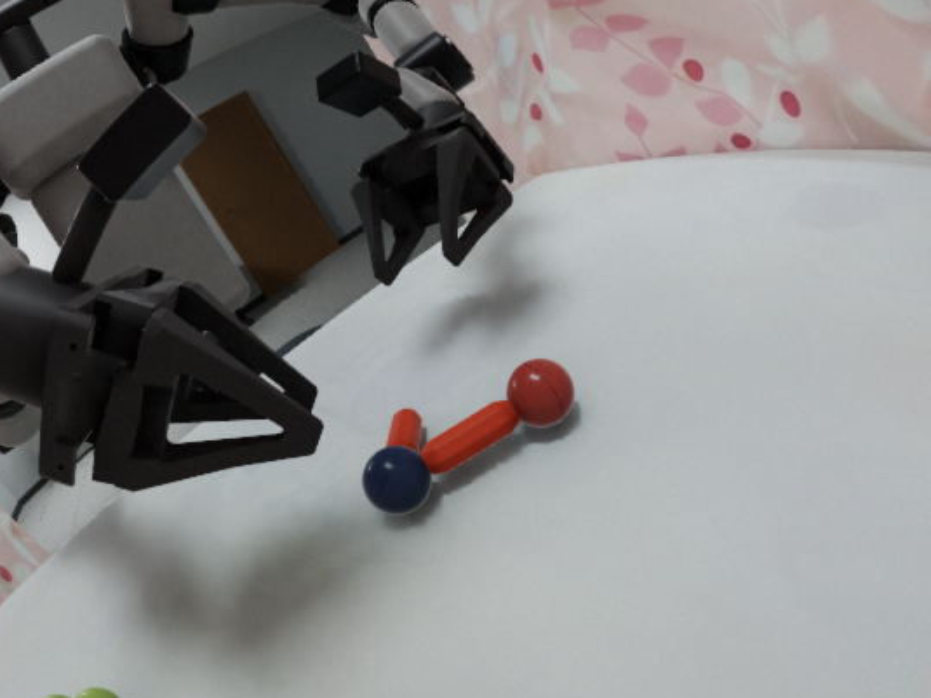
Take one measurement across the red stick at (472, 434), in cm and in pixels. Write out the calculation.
True size ≈ 5.1 cm
Opposite edges: (425, 464), (514, 409)
Size in the image = √((514 - 425)² + (464 - 409)²) = 105 px
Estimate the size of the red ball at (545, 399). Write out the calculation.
True size ≈ 3.3 cm
Opposite edges: (523, 363), (559, 421)
Size in the image = √((559 - 523)² + (421 - 363)²) = 68 px
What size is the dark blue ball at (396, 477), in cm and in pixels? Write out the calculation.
True size ≈ 3.3 cm
Opposite edges: (396, 445), (396, 514)
Size in the image = 514 - 445 = 69 px
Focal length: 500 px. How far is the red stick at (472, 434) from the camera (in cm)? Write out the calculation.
Distance = focal length × true size / size in the image = 500 × 5.1 / 105 = 24.3 cm
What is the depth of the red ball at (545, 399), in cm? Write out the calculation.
Distance = focal length × true size / size in the image = 500 × 3.3 / 68 = 24.3 cm
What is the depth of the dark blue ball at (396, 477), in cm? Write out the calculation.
Distance = focal length × true size / size in the image = 500 × 3.3 / 69 = 23.9 cm
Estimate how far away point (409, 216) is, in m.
0.360
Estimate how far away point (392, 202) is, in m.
0.345
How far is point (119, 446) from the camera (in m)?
0.155
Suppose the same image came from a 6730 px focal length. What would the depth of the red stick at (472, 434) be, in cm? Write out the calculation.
Distance = focal length × true size / size in the image = 6730 × 5.1 / 105 = 326.9 cm
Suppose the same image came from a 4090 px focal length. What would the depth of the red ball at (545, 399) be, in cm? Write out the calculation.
Distance = focal length × true size / size in the image = 4090 × 3.3 / 68 = 198.5 cm
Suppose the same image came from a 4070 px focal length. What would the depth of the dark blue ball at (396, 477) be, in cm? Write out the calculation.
Distance = focal length × true size / size in the image = 4070 × 3.3 / 69 = 194.7 cm
